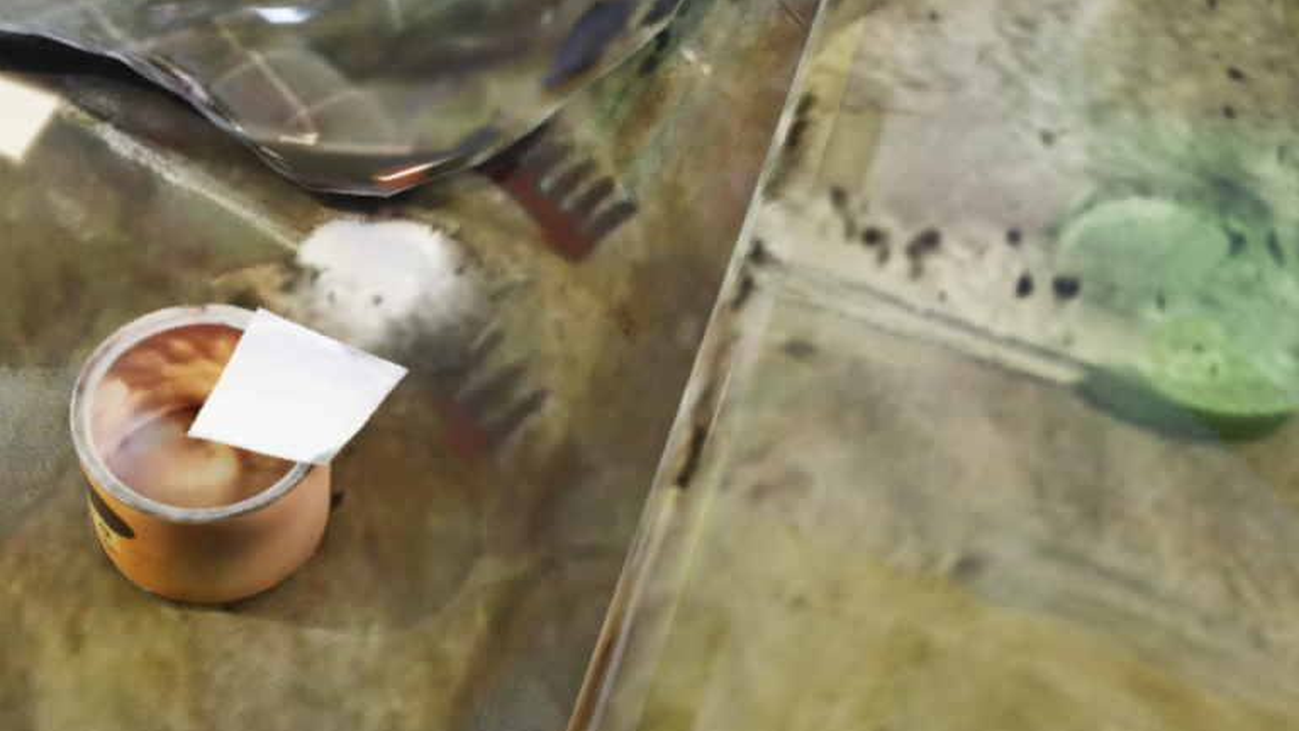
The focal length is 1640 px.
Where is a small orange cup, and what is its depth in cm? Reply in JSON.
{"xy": [206, 516], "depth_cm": 51.2}
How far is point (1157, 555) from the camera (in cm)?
42.0
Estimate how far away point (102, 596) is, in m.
0.56
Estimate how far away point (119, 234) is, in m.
0.64
